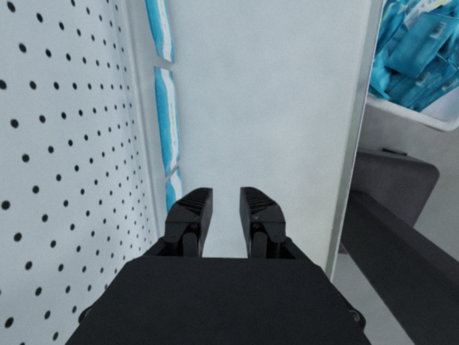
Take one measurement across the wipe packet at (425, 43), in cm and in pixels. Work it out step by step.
Real size ≈ 7.3 cm
Edges: (408, 31), (436, 52)
Size in the image = √((436 - 408)² + (52 - 31)²) = 35 px
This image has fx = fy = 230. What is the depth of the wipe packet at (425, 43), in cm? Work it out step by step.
Depth = focal length × real size / size in the image = 230 × 7.3 / 35 = 48.0 cm
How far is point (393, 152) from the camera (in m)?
1.01
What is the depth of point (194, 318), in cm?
6.6
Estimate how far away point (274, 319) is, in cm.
6.6
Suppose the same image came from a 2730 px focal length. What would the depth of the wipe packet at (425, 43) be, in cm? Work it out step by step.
Depth = focal length × real size / size in the image = 2730 × 7.3 / 35 = 569.4 cm
